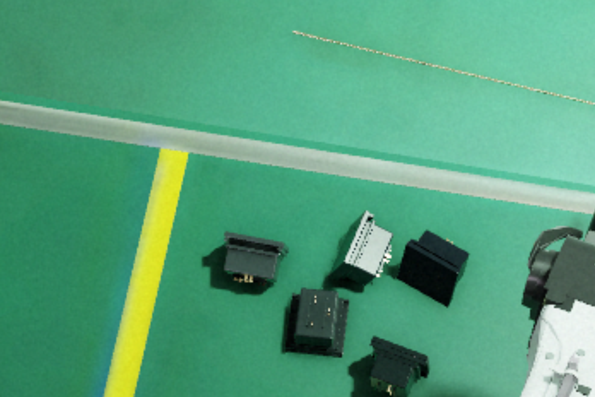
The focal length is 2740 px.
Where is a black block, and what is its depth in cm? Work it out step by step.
Pixel: (400, 361)
Endpoints: (387, 391), (403, 347)
Apparent size = sqrt((403 - 387)**2 + (391 - 347)**2) = 47 px
Actual size ~ 3.4 cm
Depth = focal length * actual size / apparent size = 2740 * 3.4 / 47 = 198.2 cm
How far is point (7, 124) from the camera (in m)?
2.12
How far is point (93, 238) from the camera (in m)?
2.08
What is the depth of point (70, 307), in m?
2.05
